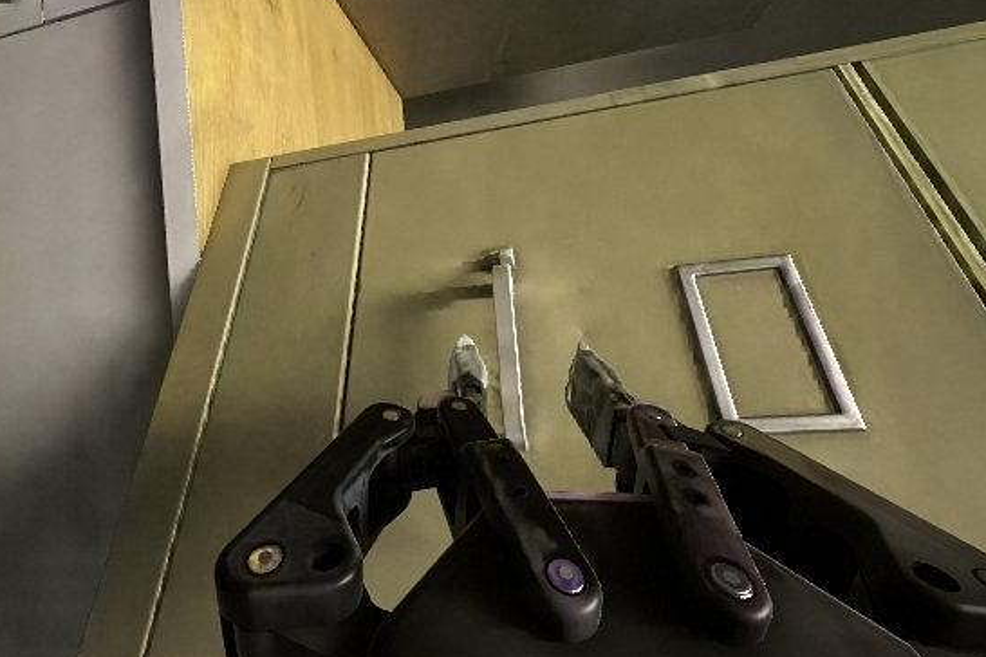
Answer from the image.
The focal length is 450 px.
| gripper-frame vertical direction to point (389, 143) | up |
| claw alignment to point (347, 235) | 95 millimetres left; 30 millimetres up |
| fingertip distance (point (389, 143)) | 229 millimetres |
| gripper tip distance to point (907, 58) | 315 millimetres |
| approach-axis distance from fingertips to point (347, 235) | 144 millimetres |
